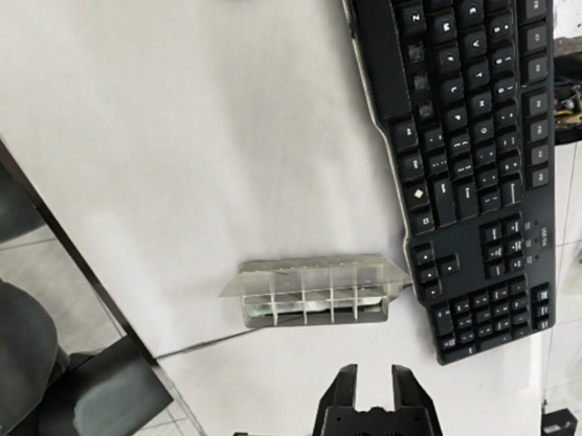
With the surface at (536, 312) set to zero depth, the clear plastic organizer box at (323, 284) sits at -6 cm.
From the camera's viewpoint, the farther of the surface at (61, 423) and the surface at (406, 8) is the surface at (61, 423).
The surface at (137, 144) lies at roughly 26 cm from the camera.
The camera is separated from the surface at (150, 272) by 30 cm.
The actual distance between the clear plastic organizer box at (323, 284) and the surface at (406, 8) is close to 18 cm.
